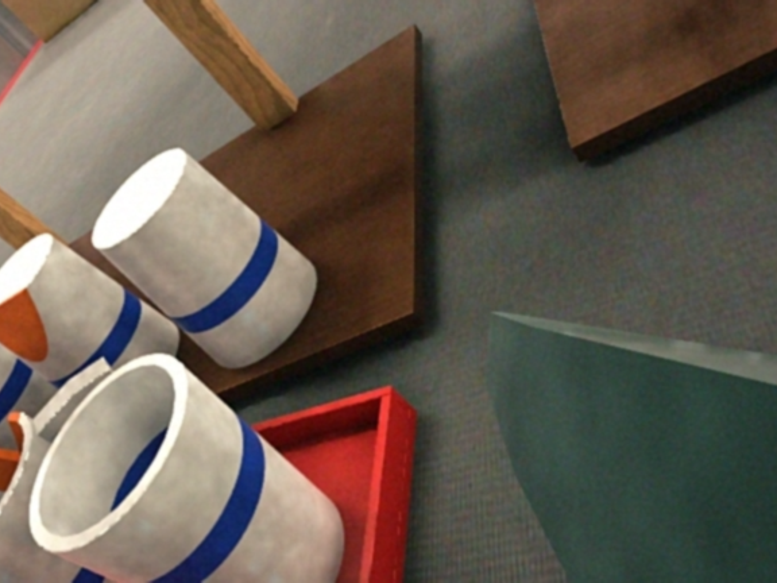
Between the spot at (3, 401) and the spot at (223, 286), the closer to the fingers is the spot at (223, 286).
